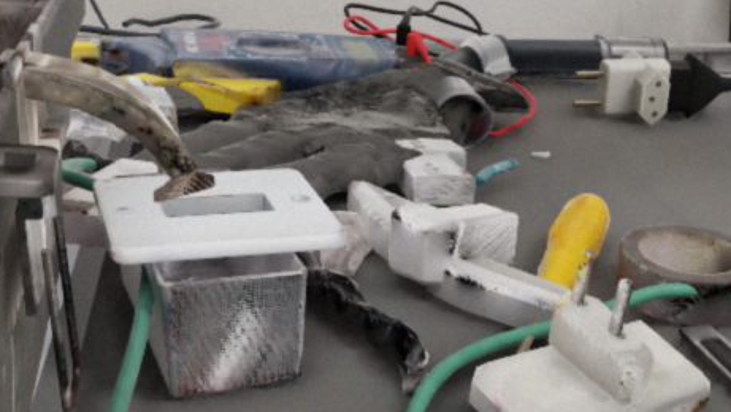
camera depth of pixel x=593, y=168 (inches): 22.8
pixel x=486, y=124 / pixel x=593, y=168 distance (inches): 2.6
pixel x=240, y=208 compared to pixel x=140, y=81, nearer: pixel x=240, y=208
